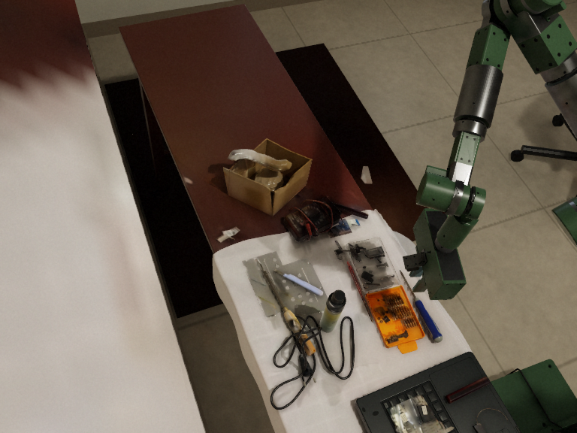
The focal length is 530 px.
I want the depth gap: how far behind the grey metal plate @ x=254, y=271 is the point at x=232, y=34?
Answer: approx. 0.43 m
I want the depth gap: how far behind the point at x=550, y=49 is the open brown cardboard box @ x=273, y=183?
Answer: approx. 0.42 m
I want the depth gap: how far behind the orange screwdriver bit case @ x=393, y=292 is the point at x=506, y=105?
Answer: approx. 1.48 m
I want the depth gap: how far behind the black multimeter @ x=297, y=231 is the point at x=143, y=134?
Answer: approx. 1.09 m
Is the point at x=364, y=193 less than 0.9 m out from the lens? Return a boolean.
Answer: false
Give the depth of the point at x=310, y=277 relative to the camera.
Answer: approx. 1.16 m
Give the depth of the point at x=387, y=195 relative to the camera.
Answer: approx. 2.24 m
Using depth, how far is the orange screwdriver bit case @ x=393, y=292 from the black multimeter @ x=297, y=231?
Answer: approx. 0.25 m
